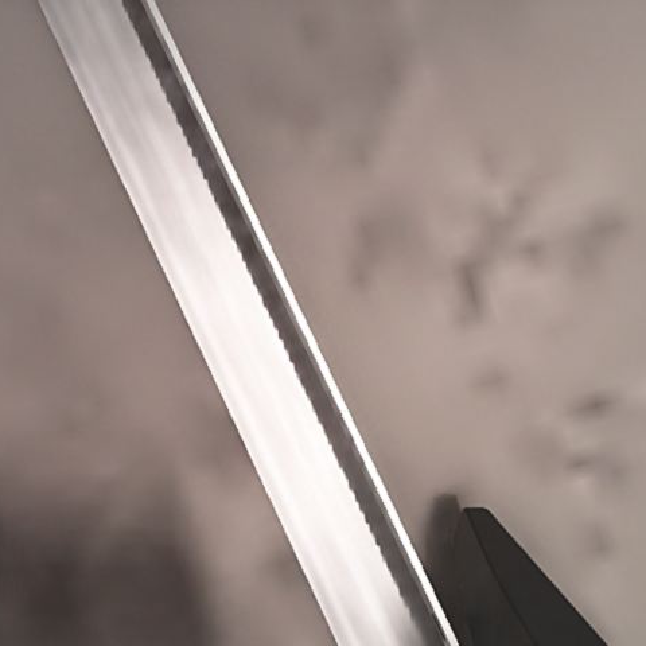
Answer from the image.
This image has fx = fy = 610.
Along the tool axis, the silver metal angle strip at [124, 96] sits beyond the tool tip by 55 millimetres.
Comparing distances from the fingertips to the surface at [105, 96] and to the surface at [291, 455], the shorter one belongs to the surface at [291, 455].
I need to move sideways to line up with the silver metal angle strip, and the move is 19 millimetres to the left.
Relative to the jaws, the side-to-side position of the surface at [182, 150] is 8 millimetres to the left.
Along the tool axis, the surface at [182, 150] sits beyond the tool tip by 48 millimetres.
